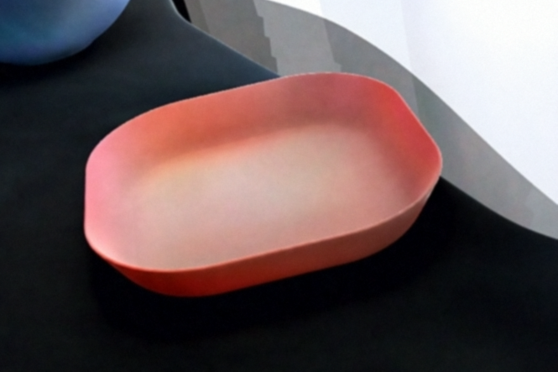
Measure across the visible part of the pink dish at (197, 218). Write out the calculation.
Physical span ≈ 13.6 cm
Opposite edges: (83, 225), (434, 141)
Span in pixels = sqrt((434 - 83)^2 + (225 - 141)^2) = 361 px
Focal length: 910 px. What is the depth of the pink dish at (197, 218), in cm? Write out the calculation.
Distance = focal length * physical span / span in pixels = 910 * 13.6 / 361 = 34.3 cm
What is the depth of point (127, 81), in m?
0.503
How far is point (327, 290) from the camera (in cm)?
30.8
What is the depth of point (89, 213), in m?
0.341
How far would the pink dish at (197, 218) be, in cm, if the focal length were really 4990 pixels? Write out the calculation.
Distance = focal length * physical span / span in pixels = 4990 * 13.6 / 361 = 188.0 cm
